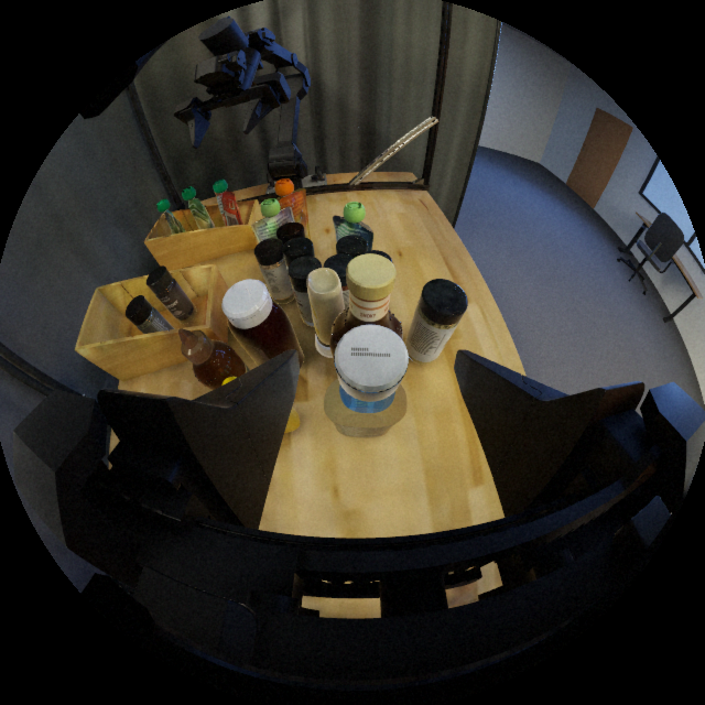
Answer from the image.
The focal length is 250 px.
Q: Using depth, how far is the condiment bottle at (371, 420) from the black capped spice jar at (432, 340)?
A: about 146 mm
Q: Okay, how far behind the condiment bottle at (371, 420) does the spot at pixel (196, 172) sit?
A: about 505 mm
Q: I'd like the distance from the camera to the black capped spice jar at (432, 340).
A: about 296 mm
